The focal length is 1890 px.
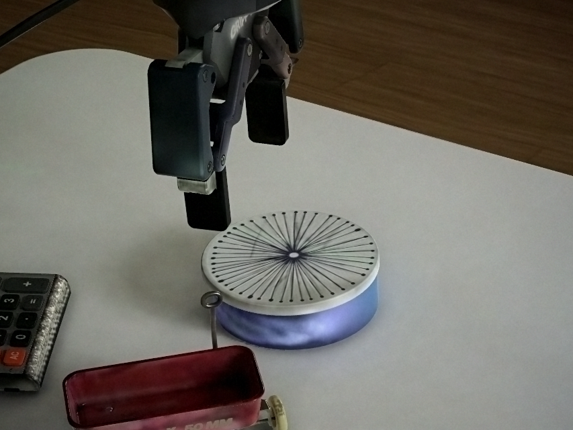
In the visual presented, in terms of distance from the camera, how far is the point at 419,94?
2.892 meters

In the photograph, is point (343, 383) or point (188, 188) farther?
point (343, 383)

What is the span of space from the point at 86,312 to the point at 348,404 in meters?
0.180

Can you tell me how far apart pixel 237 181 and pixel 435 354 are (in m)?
0.232

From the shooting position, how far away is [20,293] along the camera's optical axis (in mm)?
1099

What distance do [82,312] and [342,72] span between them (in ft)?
6.219

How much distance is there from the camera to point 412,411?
1006 millimetres

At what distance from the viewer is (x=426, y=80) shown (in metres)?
2.931

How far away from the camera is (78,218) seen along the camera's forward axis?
119.6 cm

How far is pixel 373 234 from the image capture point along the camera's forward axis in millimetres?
1161

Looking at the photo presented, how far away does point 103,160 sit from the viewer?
1258 millimetres

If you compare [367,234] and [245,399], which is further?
[367,234]

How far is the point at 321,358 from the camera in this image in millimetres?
1052

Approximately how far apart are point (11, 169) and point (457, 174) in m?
0.296

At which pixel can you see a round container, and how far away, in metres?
(314, 263), 1.074 metres

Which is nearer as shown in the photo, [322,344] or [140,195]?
[322,344]

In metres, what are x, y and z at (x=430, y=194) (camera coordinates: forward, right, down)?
(1.198, 0.091, -0.013)

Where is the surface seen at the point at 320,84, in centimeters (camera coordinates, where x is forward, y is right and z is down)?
(293.8, 5.2, -20.3)

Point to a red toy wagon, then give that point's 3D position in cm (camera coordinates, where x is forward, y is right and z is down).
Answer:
(200, 388), at (99.4, -4.5, 9.1)
